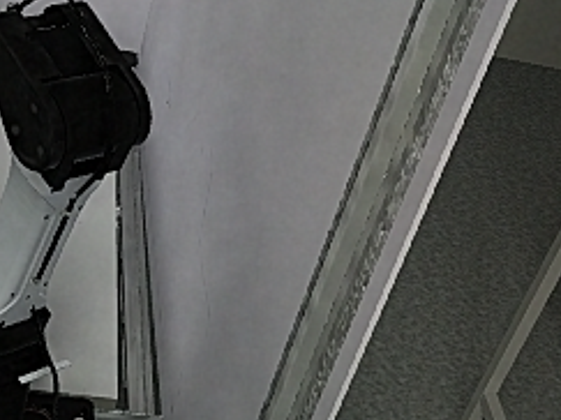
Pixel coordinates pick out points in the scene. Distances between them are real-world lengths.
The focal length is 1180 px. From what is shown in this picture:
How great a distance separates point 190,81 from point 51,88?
0.530m

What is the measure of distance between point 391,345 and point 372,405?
21.2 centimetres

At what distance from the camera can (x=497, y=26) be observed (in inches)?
23.84

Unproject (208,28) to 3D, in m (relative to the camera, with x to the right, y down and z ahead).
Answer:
(-0.079, -0.201, 1.317)

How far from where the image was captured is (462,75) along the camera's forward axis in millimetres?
639

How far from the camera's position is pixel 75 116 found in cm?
85.6

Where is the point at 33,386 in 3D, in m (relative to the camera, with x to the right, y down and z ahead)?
(-0.251, 0.179, 1.193)

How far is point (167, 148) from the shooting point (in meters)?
1.474

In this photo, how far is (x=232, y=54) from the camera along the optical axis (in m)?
1.188

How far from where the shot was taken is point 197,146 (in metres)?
1.295

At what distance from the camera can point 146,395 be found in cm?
125.4

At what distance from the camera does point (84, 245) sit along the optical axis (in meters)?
1.395

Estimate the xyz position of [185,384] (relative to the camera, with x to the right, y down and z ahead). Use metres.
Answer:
(-0.096, 0.177, 1.195)

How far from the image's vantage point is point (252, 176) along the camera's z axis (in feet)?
3.424

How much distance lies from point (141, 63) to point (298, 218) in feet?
3.087
